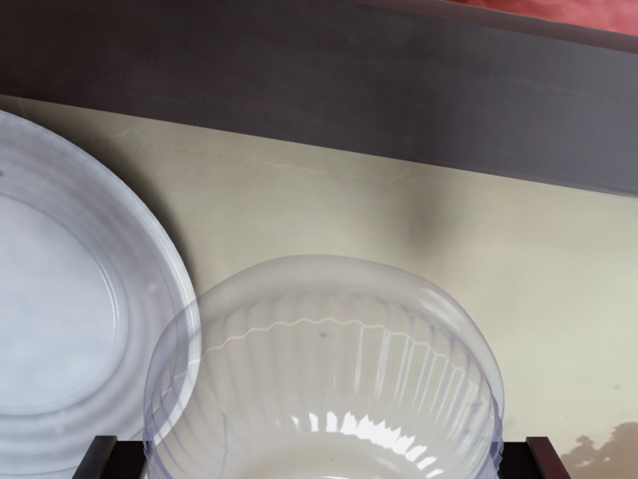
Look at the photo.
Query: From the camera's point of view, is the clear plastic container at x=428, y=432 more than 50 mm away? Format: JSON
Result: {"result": true}
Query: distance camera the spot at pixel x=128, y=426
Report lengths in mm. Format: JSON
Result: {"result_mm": 193}
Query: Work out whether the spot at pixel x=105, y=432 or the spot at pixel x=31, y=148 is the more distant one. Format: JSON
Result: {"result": "spot at pixel x=105, y=432"}
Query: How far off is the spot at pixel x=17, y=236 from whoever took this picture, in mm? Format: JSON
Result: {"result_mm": 173}
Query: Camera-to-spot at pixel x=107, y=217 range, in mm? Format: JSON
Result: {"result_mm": 165}
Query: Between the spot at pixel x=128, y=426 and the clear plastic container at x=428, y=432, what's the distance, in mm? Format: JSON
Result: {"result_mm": 118}
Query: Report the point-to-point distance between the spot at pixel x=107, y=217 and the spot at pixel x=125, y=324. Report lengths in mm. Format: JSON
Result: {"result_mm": 38}
